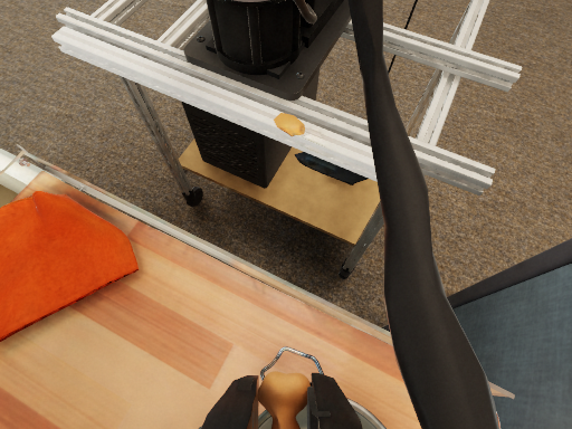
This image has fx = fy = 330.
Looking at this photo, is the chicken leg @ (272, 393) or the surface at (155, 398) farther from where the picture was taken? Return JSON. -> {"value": "surface at (155, 398)"}
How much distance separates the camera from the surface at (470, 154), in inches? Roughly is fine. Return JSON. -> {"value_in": 38}
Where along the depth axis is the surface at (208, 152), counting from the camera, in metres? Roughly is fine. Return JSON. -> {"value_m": 0.67}
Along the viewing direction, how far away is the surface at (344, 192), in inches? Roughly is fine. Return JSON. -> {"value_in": 27}
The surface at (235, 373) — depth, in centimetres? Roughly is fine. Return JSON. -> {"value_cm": 22}
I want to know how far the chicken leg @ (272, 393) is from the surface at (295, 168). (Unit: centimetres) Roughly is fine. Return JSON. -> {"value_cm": 61}
